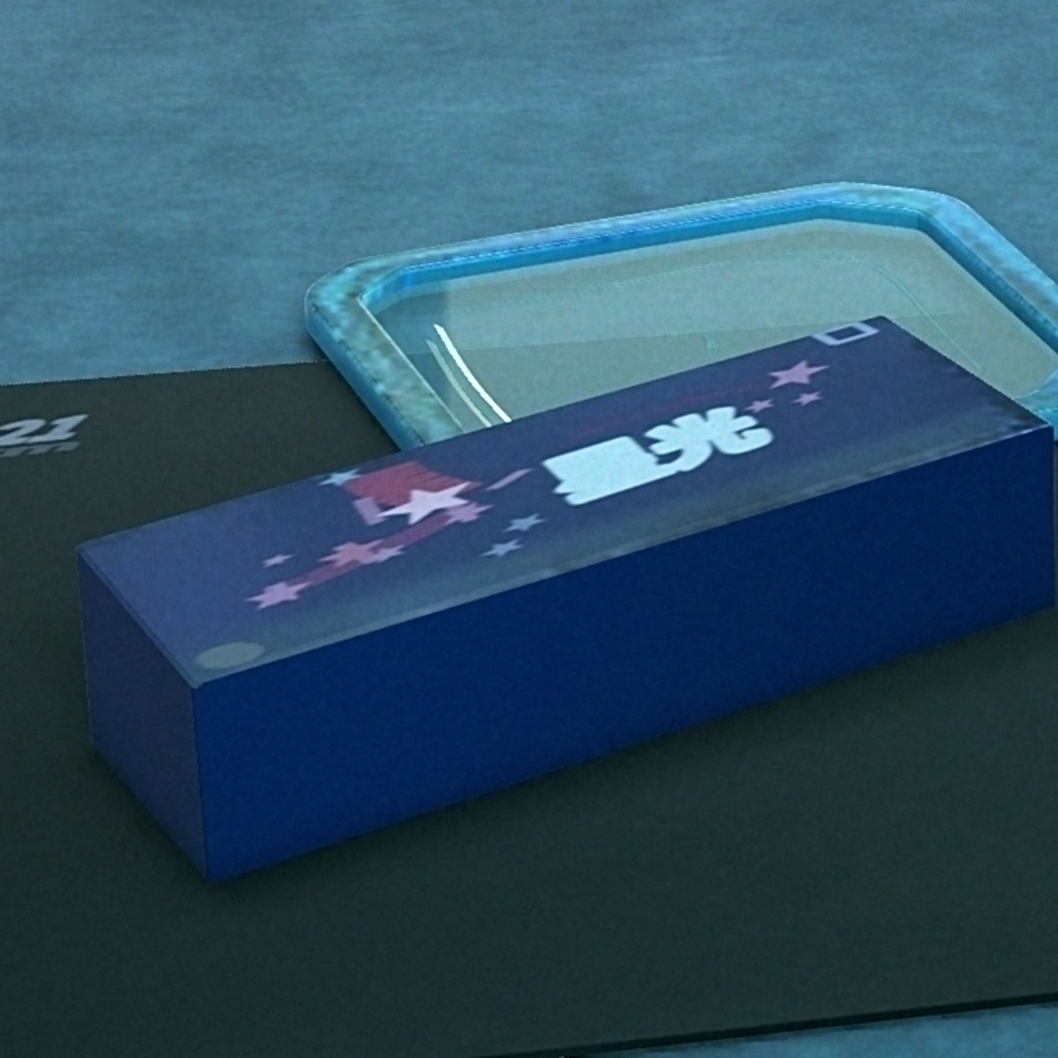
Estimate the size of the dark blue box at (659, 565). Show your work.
Real size ≈ 17.2 cm
Endpoints: (91, 728), (1053, 453)
Apparent size = √((1053 - 91)² + (728 - 453)²) = 1001 px
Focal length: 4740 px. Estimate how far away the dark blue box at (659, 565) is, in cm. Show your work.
Depth = focal length × real size / apparent size = 4740 × 17.2 / 1001 = 81.4 cm
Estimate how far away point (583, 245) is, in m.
0.95
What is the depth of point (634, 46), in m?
1.07
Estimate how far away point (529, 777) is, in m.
0.77
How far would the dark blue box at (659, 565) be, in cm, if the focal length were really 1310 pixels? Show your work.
Depth = focal length × real size / apparent size = 1310 × 17.2 / 1001 = 22.5 cm
